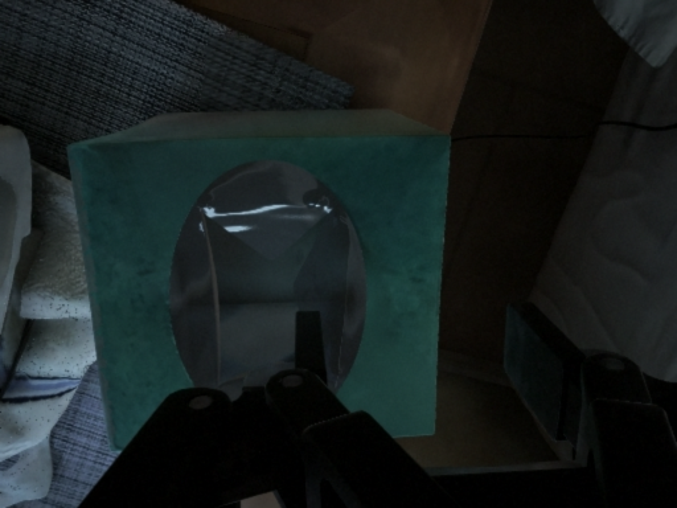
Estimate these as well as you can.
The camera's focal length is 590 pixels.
Between pixel <663, 465> and pixel <201, 52>, the one closer to the camera is pixel <663, 465>.
Between pixel <573, 166> and pixel <201, 52>, the distance is 31 inches.
distance from pixel <271, 479> to pixel <181, 483> is roughly 1 inch
Pixel <181, 483> appears at a camera distance of 4 inches.
For pixel <271, 479> versus pixel <78, 62>, closer to the camera is pixel <271, 479>.
